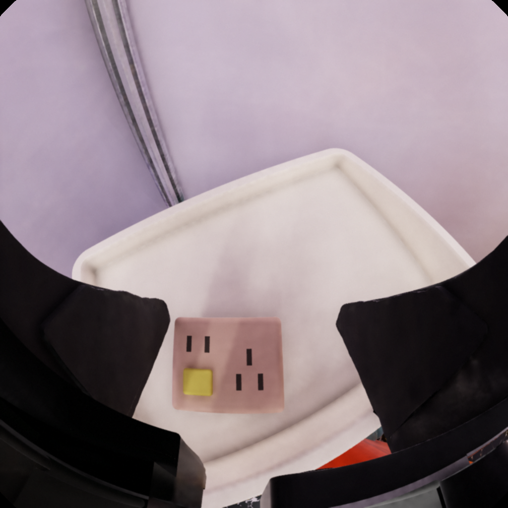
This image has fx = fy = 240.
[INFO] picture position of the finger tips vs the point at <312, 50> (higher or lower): Lower
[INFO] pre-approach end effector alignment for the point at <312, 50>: Right 0.052 m / up 0.157 m
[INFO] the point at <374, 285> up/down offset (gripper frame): Down 0.029 m
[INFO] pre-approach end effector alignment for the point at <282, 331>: Right 0.019 m / down 0.047 m
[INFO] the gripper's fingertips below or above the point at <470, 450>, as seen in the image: Above
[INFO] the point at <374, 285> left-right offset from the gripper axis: Right 0.090 m
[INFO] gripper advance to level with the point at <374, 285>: 0.051 m
